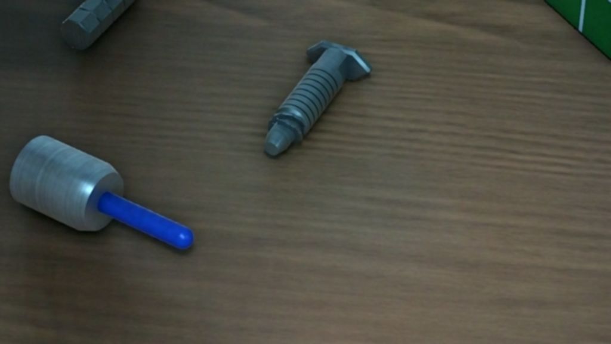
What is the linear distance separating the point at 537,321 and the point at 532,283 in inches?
0.53

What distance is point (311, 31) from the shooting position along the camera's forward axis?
522mm

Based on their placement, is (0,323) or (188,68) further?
(188,68)

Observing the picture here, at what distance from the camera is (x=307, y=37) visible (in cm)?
51.9

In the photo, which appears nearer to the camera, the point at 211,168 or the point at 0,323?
the point at 0,323

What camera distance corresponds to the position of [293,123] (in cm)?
47.5

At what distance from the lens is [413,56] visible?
1.676 ft

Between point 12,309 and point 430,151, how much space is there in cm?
12.8

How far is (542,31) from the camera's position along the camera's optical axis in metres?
0.519

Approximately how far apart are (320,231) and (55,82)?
0.343 feet

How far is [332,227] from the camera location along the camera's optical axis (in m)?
0.455

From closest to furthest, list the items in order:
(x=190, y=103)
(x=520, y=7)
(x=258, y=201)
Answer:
1. (x=258, y=201)
2. (x=190, y=103)
3. (x=520, y=7)

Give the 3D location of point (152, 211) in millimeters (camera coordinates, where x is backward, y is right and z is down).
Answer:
(-443, -41, 11)

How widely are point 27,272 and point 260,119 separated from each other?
0.287ft

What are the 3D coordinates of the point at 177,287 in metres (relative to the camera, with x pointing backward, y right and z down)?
(-0.440, -0.034, 0.031)

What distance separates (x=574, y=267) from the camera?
442 millimetres

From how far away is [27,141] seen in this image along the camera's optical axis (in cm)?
48.5
